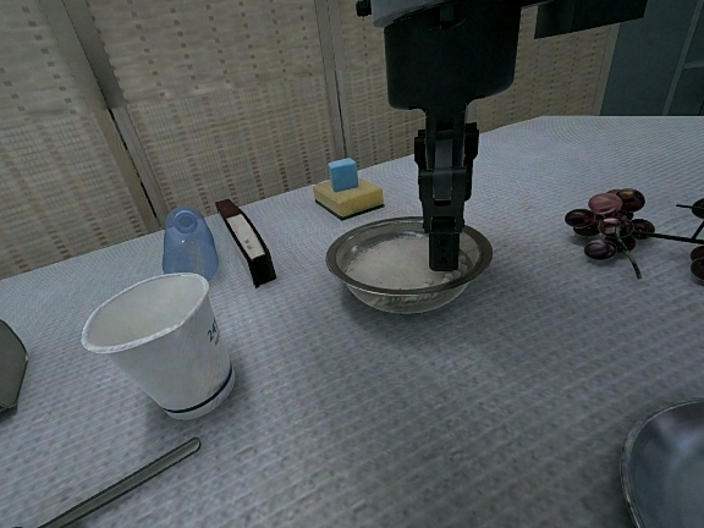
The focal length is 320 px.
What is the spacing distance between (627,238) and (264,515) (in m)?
0.34

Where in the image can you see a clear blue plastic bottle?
(193, 247)

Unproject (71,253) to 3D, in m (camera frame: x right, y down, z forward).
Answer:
(-0.516, -0.019, 0.524)

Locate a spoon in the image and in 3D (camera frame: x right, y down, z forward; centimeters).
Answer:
(116,490), at (-13.1, 12.5, 16.1)

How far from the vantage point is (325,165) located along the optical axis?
0.82m

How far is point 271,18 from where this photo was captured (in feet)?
2.05

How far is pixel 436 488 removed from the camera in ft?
0.53

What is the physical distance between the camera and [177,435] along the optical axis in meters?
0.19

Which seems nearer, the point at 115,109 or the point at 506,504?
the point at 506,504

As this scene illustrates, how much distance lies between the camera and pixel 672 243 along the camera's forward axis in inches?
12.74

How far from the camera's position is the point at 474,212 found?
1.415 ft

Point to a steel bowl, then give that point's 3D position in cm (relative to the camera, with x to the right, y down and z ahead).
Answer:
(422, 298), at (4.8, 2.6, 24.8)

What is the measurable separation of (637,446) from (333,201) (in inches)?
15.01

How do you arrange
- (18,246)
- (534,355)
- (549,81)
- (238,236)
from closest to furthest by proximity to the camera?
(534,355) < (238,236) < (18,246) < (549,81)

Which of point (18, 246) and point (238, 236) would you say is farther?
point (18, 246)

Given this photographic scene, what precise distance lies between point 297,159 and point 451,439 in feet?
2.29

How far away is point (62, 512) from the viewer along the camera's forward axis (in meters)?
0.16

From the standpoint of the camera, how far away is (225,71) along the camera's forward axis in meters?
0.60

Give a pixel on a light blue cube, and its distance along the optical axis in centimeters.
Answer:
(340,180), 47.6 centimeters

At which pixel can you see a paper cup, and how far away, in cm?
(168,363), 17.2 cm

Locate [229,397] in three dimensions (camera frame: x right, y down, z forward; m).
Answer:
(-0.088, 0.093, 0.215)

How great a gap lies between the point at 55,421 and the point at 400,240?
1.069 ft
